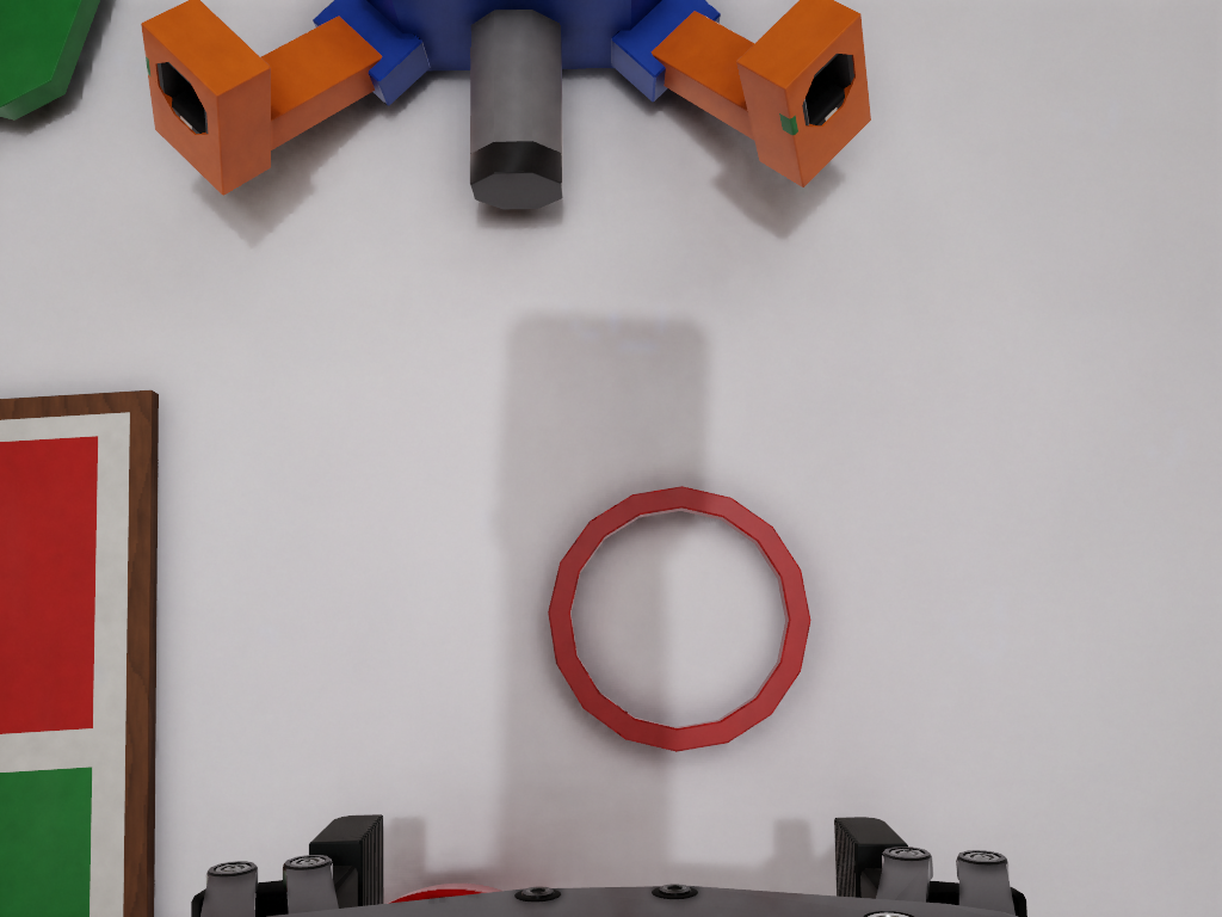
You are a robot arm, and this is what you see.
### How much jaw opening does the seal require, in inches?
approx. 2.2 in

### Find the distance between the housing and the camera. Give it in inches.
approx. 9.7 in

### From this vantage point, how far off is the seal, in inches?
approx. 9.7 in

